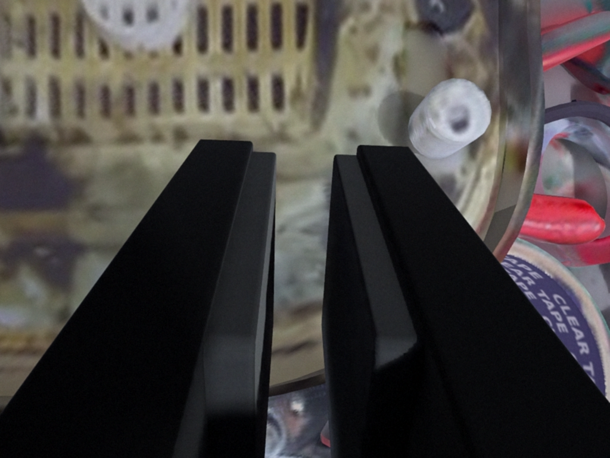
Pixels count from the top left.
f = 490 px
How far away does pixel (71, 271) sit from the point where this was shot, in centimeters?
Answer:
approx. 13.4 centimeters
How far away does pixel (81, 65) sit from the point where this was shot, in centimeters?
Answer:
approx. 13.1 centimeters
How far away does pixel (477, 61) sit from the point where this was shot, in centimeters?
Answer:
approx. 13.1 centimeters
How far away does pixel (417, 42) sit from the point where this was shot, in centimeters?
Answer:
approx. 12.9 centimeters
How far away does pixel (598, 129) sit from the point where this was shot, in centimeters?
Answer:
approx. 18.9 centimeters
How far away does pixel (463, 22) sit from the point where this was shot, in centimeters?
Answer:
approx. 13.1 centimeters
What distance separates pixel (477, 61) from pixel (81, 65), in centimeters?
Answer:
approx. 10.6 centimeters
